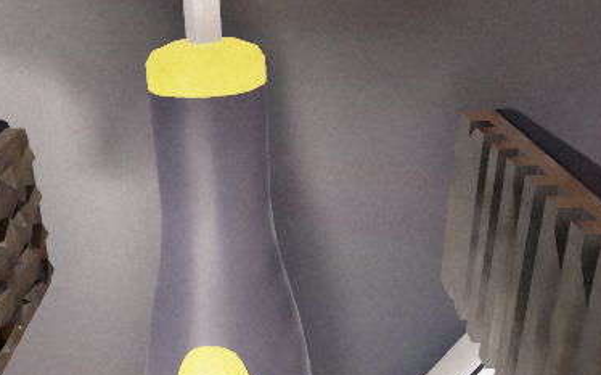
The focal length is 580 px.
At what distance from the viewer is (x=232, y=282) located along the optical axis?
7.7cm

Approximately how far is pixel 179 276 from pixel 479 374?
0.056m

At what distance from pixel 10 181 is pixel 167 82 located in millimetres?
21

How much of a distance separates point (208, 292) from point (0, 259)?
26 millimetres

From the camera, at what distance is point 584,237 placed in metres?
0.045

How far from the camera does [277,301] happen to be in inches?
3.24

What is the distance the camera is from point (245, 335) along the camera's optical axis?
0.259ft

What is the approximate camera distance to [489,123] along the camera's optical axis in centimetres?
6.6

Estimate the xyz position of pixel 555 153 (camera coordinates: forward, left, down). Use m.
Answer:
(0.059, -0.024, -0.004)

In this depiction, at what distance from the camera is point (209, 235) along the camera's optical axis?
75mm

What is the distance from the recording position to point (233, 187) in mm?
73

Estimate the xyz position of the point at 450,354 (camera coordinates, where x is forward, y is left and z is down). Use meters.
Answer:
(0.109, -0.026, 0.029)

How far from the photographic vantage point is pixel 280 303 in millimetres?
83

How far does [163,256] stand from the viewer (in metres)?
0.080

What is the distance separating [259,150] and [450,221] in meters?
0.026

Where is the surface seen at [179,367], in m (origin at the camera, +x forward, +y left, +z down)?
(0.080, 0.017, 0.024)
